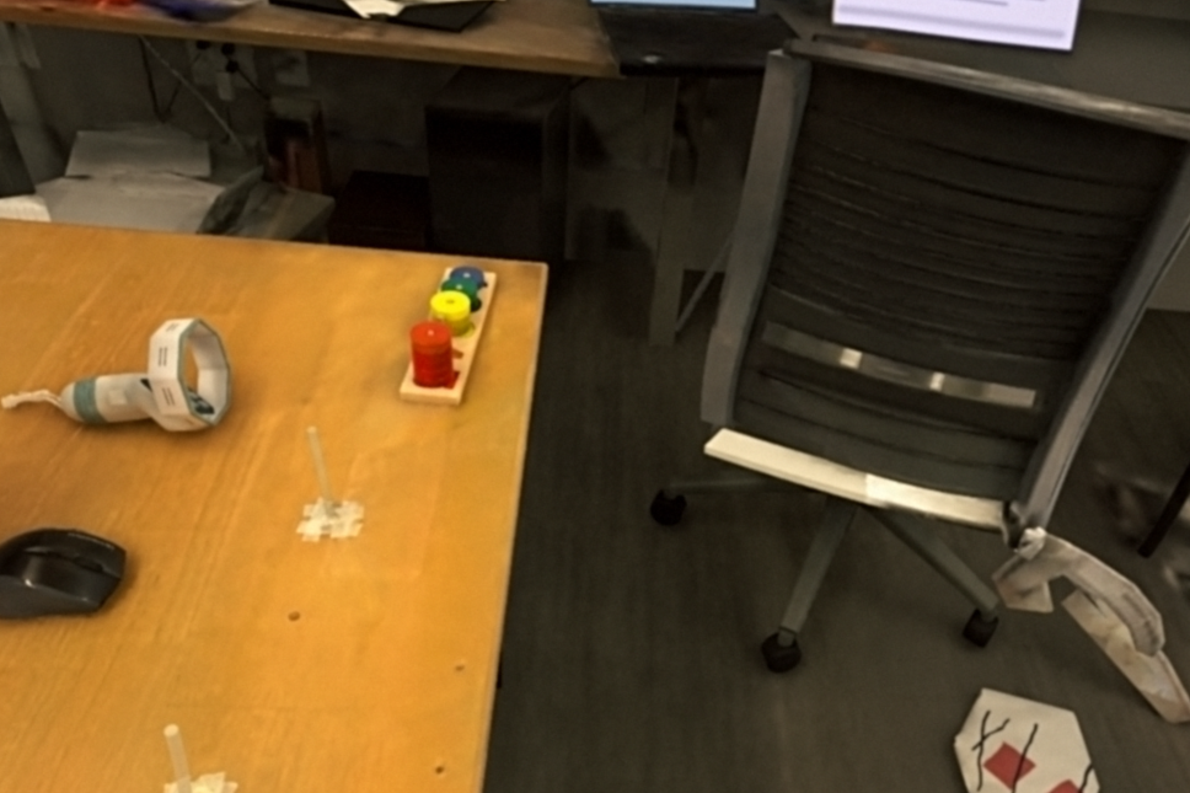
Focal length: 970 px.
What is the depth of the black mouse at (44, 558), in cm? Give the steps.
Real size ~ 6.5 cm
Edges: (42, 527), (48, 615)
Size in pixels = sqrt((48 - 42)**2 + (615 - 527)**2) = 88 px
Depth = focal length * real size / size in pixels = 970 * 6.5 / 88 = 71.6 cm
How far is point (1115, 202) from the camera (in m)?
1.01
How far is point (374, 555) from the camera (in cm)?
76.9
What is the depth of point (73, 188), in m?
2.08
